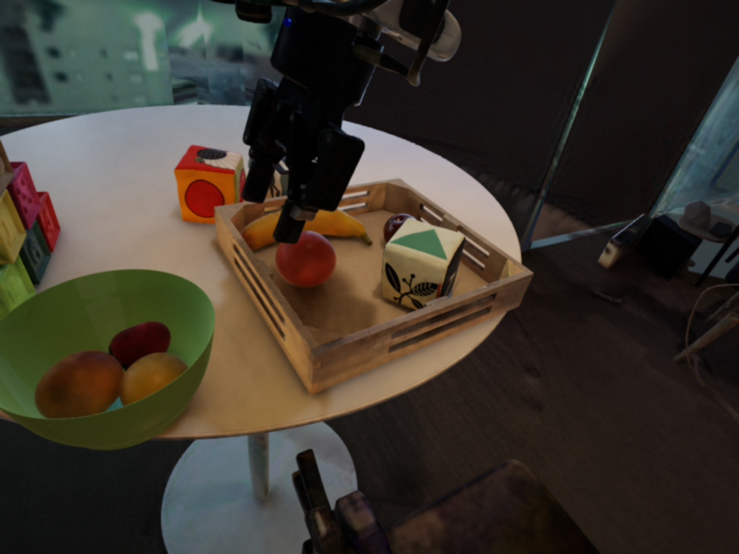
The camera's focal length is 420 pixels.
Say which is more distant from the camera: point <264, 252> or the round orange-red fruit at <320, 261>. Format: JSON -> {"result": "point <264, 252>"}
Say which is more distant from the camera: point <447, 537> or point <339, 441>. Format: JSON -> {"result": "point <339, 441>"}
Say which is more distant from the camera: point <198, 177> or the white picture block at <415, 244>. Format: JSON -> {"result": "point <198, 177>"}
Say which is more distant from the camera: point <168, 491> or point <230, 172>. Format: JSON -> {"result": "point <168, 491>"}
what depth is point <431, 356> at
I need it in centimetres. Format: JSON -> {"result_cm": 45.1}
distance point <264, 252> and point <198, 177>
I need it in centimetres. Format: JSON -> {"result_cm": 13.5}
